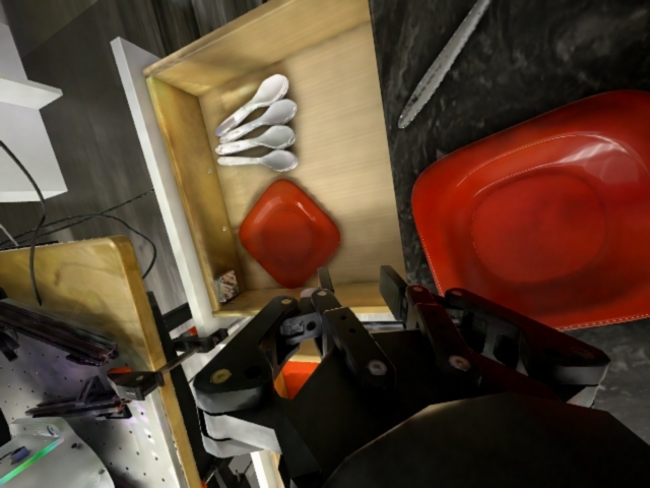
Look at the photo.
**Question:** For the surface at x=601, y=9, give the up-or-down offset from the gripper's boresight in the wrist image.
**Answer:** Moving 0.168 metres up aligns it.

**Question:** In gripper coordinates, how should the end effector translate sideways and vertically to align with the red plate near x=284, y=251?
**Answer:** The in-plane displacement from the gripper axis to the red plate near x=284, y=251 amounts to 0.073 metres left and 0.058 metres down.

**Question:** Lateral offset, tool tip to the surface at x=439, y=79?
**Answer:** Roughly 0.064 metres right.

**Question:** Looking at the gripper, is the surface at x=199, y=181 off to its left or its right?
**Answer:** Pretty sure it's left.

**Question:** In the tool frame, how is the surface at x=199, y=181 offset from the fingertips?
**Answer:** The hand-frame displacement from the fingertips to the surface at x=199, y=181 is 0.207 metres left, 0.061 metres up and 0.265 metres forward.

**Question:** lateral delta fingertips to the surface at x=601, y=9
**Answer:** It comes to 0.148 metres right.

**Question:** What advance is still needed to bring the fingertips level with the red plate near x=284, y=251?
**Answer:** Roughly 0.250 metres ahead of the tips.

